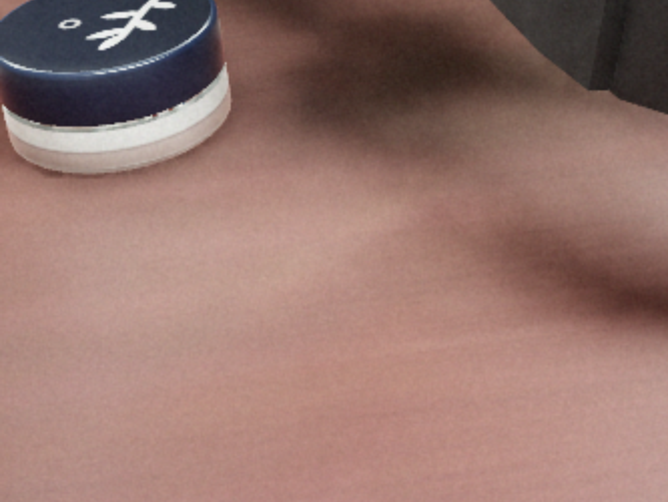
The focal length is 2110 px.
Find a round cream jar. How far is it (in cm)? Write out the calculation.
Position in the image: (95, 151)
Edges: (14, 146), (230, 109)
Span in pixels = sqrt((230 - 14)^2 + (146 - 109)^2) = 219 px
Physical span: about 5.2 cm
Distance from the camera = focal length * physical span / span in pixels = 2110 * 5.2 / 219 = 50.1 cm
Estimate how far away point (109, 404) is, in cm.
42.0
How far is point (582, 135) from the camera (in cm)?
50.6
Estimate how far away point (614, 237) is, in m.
0.465
